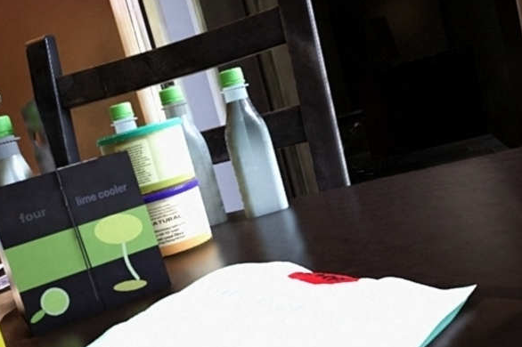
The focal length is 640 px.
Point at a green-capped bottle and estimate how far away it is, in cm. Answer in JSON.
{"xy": [1, 137], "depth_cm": 51.6}
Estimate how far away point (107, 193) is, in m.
0.48
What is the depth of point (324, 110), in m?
0.78
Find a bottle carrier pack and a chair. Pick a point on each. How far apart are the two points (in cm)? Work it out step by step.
Bottle carrier pack: at (78, 257), depth ≈ 47.5 cm
Chair: at (142, 68), depth ≈ 88.0 cm
Difference across the image ≈ 23.5 cm
Depth difference = 88.0 - 47.5 = 40.5 cm
Distance = √(difference across the image² + depth difference²) = √(23.5² + 40.5²) = 46.8 cm
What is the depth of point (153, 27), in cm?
240.1
